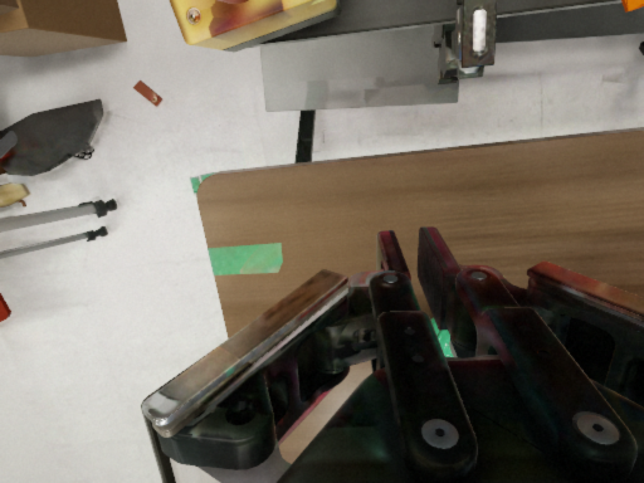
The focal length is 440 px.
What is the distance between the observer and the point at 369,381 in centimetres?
9.3

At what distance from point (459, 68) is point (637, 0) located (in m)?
0.091

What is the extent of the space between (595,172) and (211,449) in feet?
0.989

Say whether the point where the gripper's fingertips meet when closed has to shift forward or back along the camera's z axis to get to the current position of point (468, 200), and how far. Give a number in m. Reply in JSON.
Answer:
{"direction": "forward", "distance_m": 0.137}

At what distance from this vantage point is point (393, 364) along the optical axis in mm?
87

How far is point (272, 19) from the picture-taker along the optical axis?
210 millimetres

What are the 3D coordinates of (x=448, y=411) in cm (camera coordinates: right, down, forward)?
(2.2, 2.9, 7.5)

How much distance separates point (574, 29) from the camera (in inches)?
30.46

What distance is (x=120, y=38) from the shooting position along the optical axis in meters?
0.957

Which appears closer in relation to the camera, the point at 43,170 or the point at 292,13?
the point at 292,13

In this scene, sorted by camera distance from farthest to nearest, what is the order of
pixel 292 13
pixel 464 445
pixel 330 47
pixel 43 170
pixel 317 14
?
pixel 43 170, pixel 330 47, pixel 317 14, pixel 292 13, pixel 464 445

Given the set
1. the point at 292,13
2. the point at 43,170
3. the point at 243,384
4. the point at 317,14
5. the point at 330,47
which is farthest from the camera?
the point at 43,170

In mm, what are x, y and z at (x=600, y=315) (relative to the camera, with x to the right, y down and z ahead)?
(67, 18, 106)

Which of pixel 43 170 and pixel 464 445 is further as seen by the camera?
pixel 43 170

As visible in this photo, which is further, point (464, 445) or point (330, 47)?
point (330, 47)

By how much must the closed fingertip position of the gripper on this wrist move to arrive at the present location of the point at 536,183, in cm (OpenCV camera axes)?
(11.2, -4.3, 12.6)

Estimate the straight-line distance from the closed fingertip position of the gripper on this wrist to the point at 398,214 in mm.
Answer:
151

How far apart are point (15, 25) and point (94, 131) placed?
1.123 feet

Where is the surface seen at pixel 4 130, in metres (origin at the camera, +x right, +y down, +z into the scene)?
(-0.777, -0.272, 1.074)

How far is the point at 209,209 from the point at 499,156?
21.2cm

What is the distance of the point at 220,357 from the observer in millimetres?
92

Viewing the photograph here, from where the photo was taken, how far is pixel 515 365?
0.087 meters

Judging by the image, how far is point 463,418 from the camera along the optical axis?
0.242 feet

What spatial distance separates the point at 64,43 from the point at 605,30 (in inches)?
40.65

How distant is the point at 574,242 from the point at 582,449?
0.908 ft

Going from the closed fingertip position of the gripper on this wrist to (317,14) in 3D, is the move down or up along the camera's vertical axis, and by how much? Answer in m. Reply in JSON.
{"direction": "up", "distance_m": 0.124}

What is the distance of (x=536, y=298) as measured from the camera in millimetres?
117
